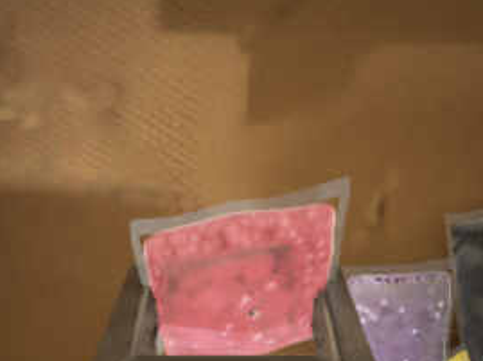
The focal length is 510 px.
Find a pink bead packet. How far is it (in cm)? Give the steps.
Pixel: (281, 255)
Edges: (154, 296), (339, 258)
Apparent size = √((339 - 154)² + (296 - 258)²) = 189 px
Physical size ≈ 4.5 cm
Depth = focal length · physical size / apparent size = 510 · 4.5 / 189 = 12.1 cm
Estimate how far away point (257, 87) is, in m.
0.227
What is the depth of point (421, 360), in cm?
20.3
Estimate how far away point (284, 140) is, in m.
0.227
